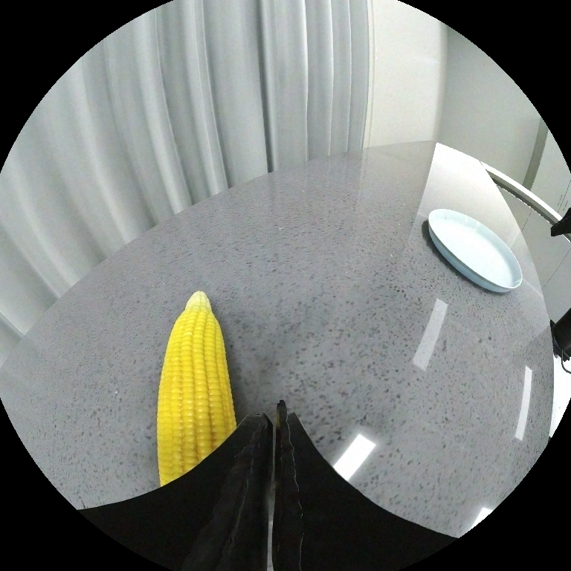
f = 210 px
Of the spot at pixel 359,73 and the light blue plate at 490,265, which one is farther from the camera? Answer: the spot at pixel 359,73
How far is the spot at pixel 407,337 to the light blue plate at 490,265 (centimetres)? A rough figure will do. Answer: 20 cm
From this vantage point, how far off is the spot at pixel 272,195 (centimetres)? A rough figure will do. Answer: 32 cm
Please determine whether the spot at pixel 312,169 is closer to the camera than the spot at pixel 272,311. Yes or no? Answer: no
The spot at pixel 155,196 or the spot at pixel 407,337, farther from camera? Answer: the spot at pixel 155,196
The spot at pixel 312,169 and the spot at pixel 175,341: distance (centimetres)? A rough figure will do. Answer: 43 cm
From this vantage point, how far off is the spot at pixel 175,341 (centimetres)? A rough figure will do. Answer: 11 cm
